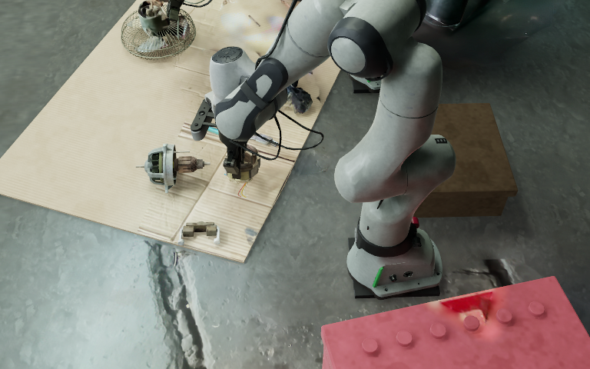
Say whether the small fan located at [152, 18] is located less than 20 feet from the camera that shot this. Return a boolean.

true

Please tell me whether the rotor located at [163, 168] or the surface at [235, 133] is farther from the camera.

rotor located at [163, 168]

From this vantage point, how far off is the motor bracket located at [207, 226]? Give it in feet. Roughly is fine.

6

